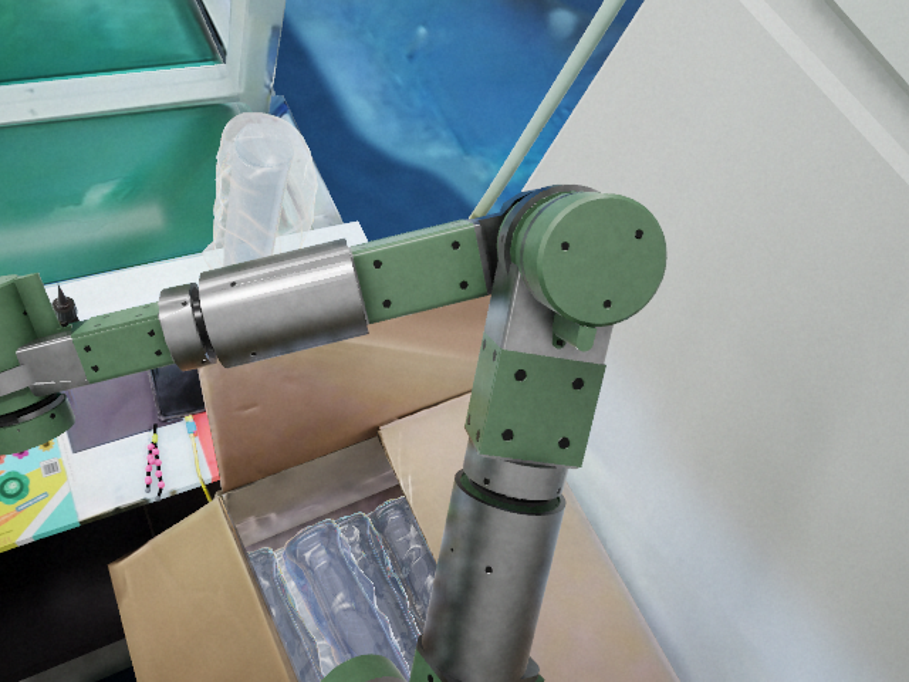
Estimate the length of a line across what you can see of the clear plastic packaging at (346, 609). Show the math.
Physical size ≈ 8.5 cm
Edges: (315, 626), (374, 595)
Apparent size = √((374 - 315)² + (626 - 595)²) = 67 px
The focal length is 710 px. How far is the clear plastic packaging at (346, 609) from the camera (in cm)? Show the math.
Distance = focal length · physical size / apparent size = 710 · 8.5 / 67 = 90.1 cm
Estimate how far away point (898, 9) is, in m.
0.444
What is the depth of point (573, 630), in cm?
75.9
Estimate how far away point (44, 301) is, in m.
0.406
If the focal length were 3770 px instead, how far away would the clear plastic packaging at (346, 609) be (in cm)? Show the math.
Distance = focal length · physical size / apparent size = 3770 · 8.5 / 67 = 478.3 cm
